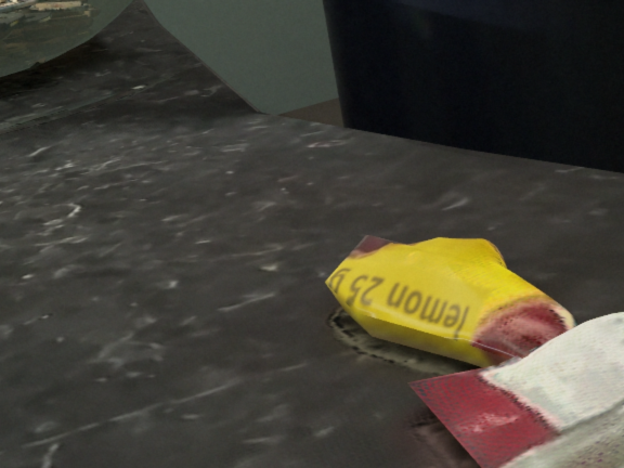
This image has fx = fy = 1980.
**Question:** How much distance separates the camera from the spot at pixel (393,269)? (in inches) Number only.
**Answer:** 14.1

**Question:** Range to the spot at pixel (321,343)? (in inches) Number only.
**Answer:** 13.8

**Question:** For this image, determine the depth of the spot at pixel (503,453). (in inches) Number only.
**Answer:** 11.0

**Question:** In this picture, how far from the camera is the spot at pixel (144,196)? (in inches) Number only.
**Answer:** 18.4

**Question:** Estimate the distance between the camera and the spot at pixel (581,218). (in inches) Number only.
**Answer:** 15.6

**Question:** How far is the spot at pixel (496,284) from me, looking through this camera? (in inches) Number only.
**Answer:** 13.3

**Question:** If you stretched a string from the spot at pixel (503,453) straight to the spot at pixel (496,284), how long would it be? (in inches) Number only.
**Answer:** 2.5

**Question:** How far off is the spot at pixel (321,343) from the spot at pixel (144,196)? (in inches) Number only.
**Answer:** 5.0

